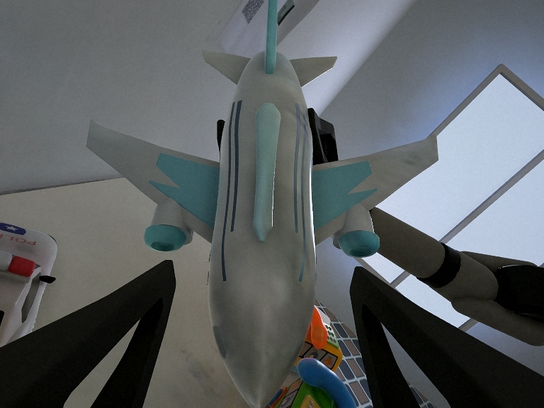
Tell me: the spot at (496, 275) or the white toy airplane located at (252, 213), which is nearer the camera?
The white toy airplane located at (252, 213) is the nearer one.
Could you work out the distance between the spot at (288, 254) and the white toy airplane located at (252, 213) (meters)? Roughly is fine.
Just about 0.02 meters.
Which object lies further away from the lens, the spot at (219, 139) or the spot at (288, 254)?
the spot at (219, 139)
